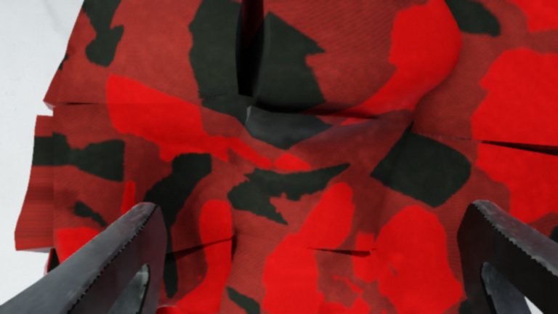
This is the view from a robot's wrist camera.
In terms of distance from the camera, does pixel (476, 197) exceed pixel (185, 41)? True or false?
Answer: True.
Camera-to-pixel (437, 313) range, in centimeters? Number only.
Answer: 17.1
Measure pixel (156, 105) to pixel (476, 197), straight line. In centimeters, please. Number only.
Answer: 13.1
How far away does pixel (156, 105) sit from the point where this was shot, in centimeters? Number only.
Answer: 15.0
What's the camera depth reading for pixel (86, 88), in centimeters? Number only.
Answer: 15.3
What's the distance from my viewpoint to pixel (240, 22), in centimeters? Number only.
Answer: 12.4
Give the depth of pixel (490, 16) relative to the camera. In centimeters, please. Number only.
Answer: 13.3
